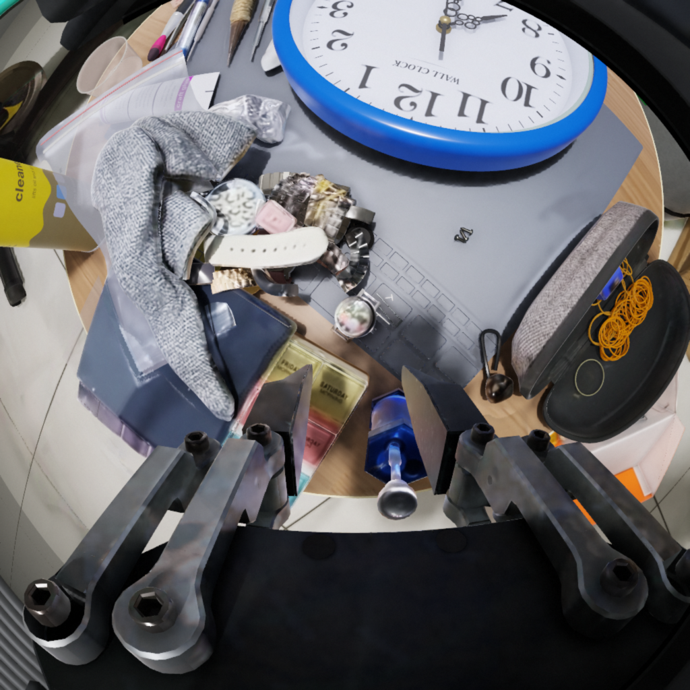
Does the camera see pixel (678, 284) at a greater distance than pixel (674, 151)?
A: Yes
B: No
B
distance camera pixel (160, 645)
2.0 cm
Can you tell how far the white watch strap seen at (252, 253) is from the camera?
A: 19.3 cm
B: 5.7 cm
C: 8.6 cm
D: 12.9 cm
A
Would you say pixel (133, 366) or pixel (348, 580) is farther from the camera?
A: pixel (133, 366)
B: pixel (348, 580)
A
